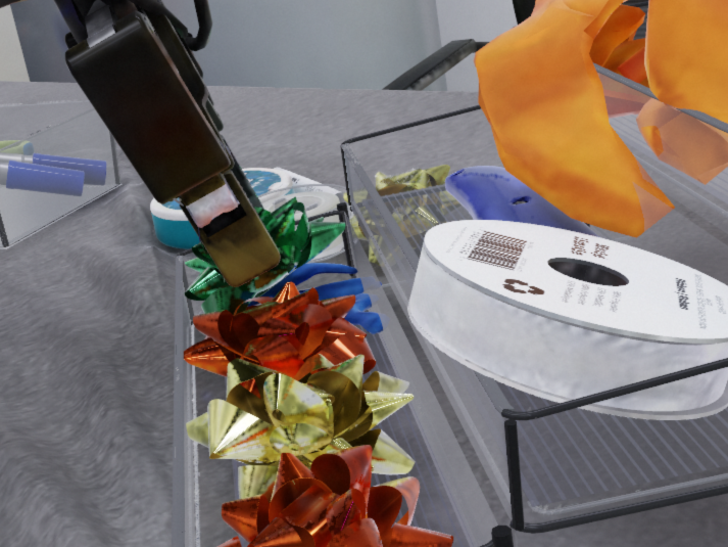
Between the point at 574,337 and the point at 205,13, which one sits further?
the point at 205,13

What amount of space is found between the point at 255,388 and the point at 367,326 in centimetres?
6.4

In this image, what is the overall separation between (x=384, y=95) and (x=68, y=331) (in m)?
0.428

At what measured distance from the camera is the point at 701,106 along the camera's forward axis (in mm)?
295

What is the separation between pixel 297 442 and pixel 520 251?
79mm

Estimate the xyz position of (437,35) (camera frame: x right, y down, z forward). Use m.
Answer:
(0.154, -0.498, 2.316)

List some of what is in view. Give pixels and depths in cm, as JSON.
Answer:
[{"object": "ribbon spool", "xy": [542, 283], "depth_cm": 25.6}]

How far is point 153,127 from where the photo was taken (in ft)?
1.127

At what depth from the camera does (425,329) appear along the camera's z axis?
26.2 cm

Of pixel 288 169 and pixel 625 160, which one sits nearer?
pixel 625 160

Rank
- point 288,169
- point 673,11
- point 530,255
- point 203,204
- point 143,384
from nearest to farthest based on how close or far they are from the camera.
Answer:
point 530,255, point 673,11, point 203,204, point 143,384, point 288,169

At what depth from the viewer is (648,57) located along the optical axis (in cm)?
30.9

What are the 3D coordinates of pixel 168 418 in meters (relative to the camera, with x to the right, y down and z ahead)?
(-0.071, 0.053, 0.398)

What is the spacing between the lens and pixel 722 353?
0.249 m

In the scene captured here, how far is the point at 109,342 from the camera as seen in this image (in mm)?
472

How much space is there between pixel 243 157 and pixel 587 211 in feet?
1.367

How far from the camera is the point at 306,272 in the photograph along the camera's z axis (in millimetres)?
457

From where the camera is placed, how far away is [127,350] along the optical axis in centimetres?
46.2
